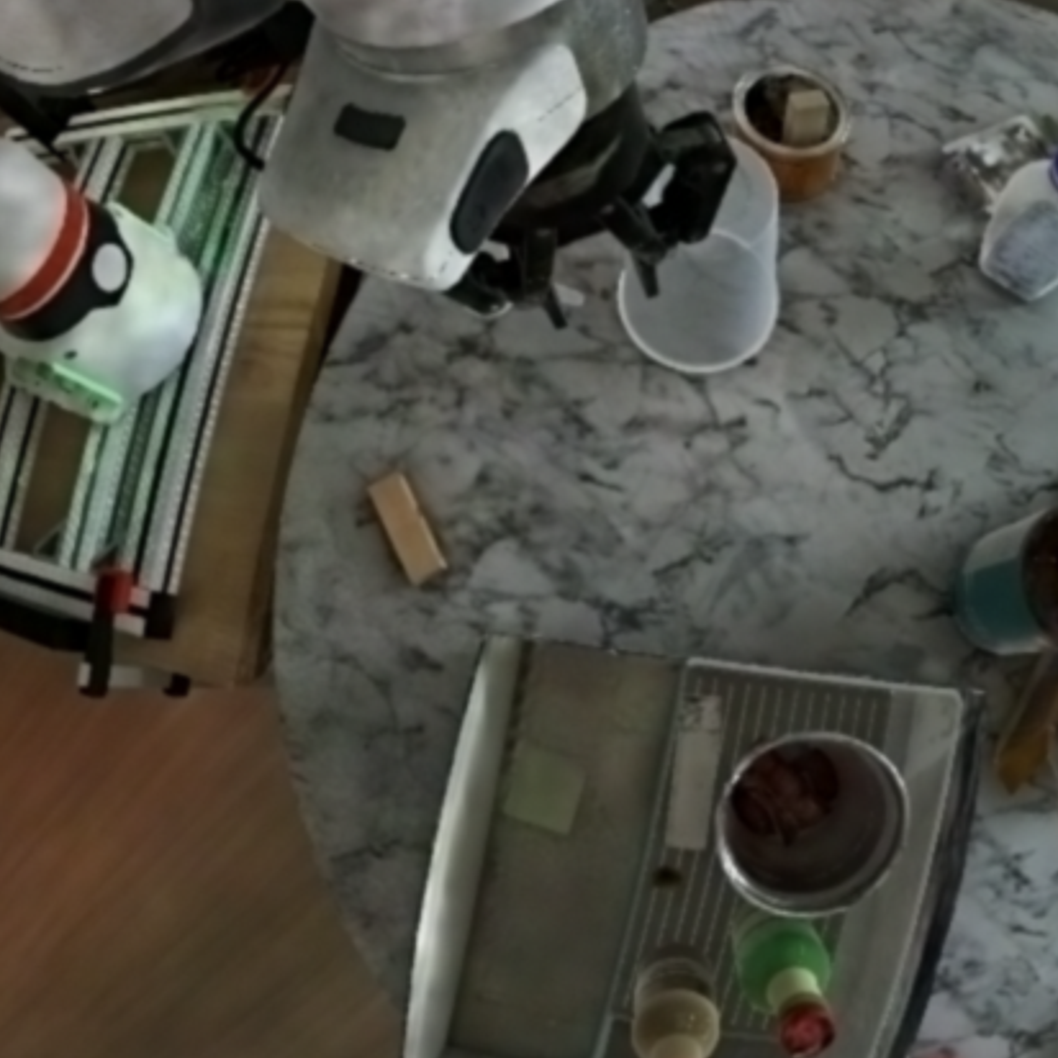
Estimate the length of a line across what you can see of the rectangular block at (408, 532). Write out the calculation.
Real span ≈ 7.7 cm
Opposite edges: (382, 478), (430, 577)
Span in pixels = √((430 - 382)² + (577 - 478)²) = 110 px
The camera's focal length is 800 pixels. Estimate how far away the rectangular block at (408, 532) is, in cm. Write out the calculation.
Distance from the camera = focal length · real span / span in pixels = 800 · 7.7 / 110 = 56.0 cm
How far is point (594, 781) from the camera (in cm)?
47.4
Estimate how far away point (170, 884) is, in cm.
127.6
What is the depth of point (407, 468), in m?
0.562
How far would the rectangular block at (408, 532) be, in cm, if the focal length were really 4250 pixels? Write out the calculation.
Distance from the camera = focal length · real span / span in pixels = 4250 · 7.7 / 110 = 297.5 cm
